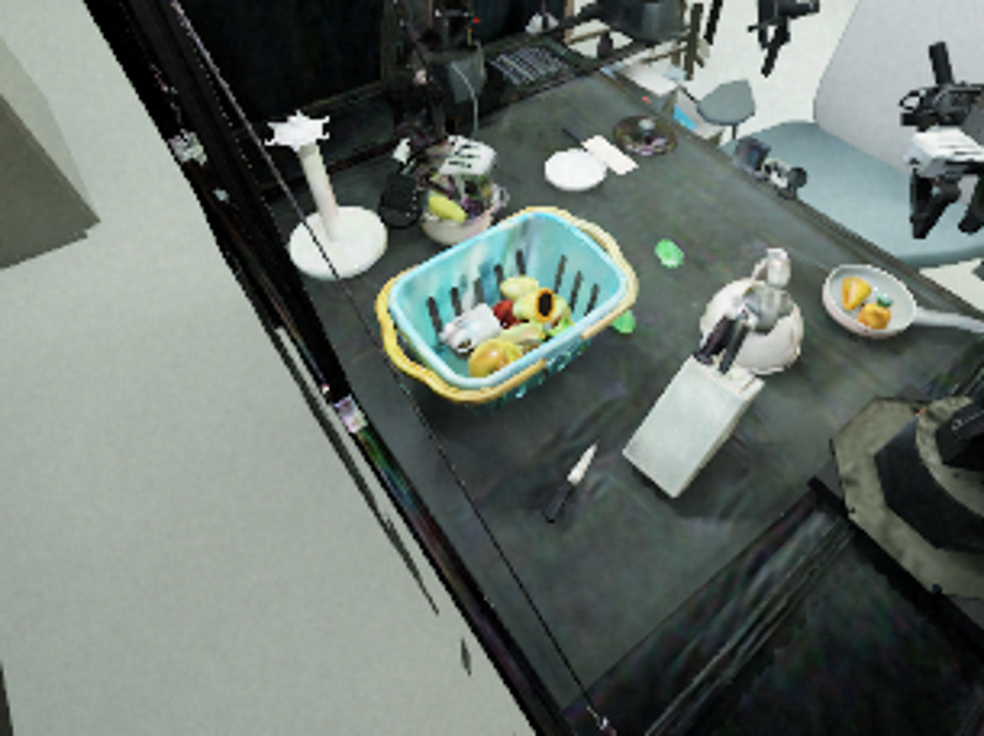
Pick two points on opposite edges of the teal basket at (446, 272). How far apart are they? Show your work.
Real span ≈ 18.9 cm
Edges: (465, 242), (549, 377)
Apparent span = √((549 − 465)² + (377 − 242)²) = 159 px
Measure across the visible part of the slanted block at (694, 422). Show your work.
Real span ≈ 7.1 cm
Edges: (661, 399), (722, 442)
Apparent span = √((722 − 661)² + (442 − 399)²) = 75 px
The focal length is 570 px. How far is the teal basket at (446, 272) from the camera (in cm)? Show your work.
Depth = focal length × real span / apparent span = 570 × 18.9 / 159 = 67.8 cm
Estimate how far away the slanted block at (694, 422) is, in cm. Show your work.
Depth = focal length × real span / apparent span = 570 × 7.1 / 75 = 54.0 cm
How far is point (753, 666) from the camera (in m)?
0.52
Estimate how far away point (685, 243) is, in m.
0.86
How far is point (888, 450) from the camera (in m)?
0.57
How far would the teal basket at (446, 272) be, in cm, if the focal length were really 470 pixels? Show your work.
Depth = focal length × real span / apparent span = 470 × 18.9 / 159 = 55.9 cm
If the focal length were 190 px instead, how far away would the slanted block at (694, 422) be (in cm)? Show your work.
Depth = focal length × real span / apparent span = 190 × 7.1 / 75 = 18.0 cm
